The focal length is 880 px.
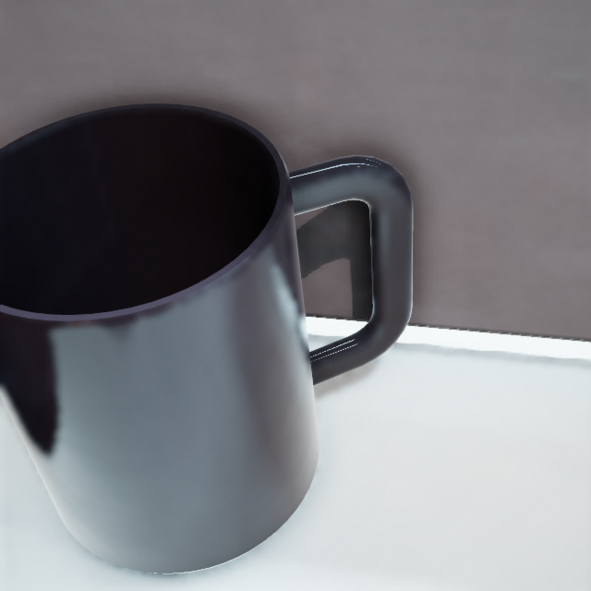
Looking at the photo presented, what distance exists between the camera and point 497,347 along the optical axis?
0.907 ft

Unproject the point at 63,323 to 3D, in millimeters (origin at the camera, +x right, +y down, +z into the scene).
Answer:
(-43, 5, 162)

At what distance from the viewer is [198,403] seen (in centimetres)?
18.2

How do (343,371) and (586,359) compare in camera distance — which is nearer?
(343,371)

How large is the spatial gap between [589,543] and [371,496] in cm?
5.7

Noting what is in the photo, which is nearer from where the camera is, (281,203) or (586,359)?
(281,203)

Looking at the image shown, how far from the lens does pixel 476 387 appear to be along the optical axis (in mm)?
265

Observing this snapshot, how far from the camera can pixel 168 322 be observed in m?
0.165

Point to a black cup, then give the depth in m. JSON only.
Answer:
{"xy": [170, 307], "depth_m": 0.163}

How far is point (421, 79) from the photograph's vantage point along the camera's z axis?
201mm

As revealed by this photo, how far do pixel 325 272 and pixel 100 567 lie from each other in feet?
0.329

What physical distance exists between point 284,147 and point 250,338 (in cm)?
6.2

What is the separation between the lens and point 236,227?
0.757 ft

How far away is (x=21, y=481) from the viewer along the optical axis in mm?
255

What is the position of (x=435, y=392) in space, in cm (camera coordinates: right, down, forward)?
(4.2, 2.9, 26.5)

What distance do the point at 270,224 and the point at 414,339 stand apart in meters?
0.117

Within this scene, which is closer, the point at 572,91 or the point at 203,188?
the point at 572,91

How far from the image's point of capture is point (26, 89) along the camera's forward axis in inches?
8.91
